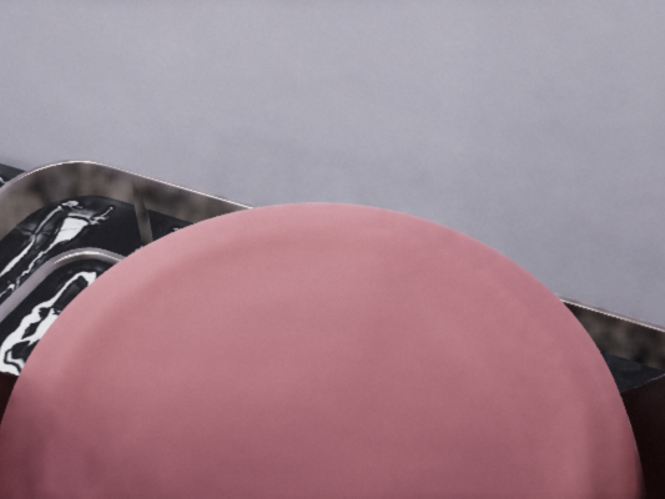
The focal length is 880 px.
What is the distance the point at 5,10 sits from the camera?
0.394 meters

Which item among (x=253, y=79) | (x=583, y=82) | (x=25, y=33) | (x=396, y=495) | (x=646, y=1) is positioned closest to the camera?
(x=396, y=495)

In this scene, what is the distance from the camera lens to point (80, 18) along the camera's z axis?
376 millimetres

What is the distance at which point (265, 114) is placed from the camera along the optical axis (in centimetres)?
36.9

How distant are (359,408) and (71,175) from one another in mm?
216

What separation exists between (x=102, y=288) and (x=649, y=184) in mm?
267

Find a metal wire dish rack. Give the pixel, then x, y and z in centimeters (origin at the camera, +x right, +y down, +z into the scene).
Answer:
(25, 191), at (-9.3, -1.8, 26.6)

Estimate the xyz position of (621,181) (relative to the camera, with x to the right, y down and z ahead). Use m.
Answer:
(0.103, -0.024, 0.315)

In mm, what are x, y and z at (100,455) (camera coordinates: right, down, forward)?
(-18, 16, 69)

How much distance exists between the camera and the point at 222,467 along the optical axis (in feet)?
0.224

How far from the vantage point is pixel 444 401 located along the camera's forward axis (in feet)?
0.239

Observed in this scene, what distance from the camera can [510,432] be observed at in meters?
0.070

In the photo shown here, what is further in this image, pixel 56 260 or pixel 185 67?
pixel 185 67

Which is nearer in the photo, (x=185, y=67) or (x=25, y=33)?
(x=185, y=67)

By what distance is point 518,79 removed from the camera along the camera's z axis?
30.4 cm

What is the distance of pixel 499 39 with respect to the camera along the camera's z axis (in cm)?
29.6

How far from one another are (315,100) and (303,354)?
0.283 m

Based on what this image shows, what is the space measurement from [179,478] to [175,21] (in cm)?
31.1
